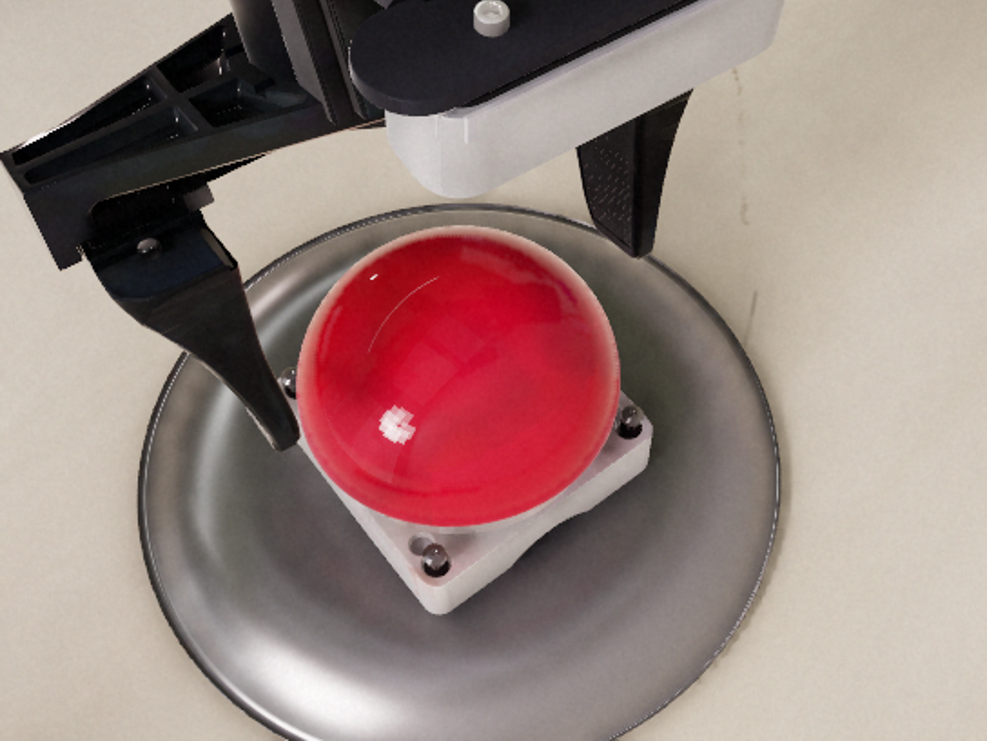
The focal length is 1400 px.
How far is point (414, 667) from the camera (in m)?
0.389
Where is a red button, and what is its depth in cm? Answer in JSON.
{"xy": [469, 378], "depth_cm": 35.7}
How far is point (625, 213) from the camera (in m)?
0.364
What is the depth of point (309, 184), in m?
0.505
